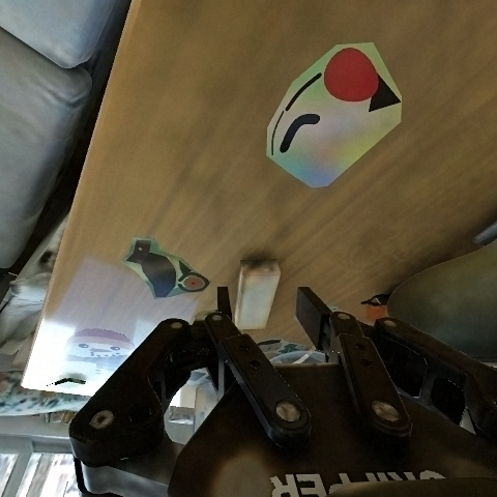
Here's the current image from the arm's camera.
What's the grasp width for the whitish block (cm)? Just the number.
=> 2.8
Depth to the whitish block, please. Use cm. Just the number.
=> 19.1
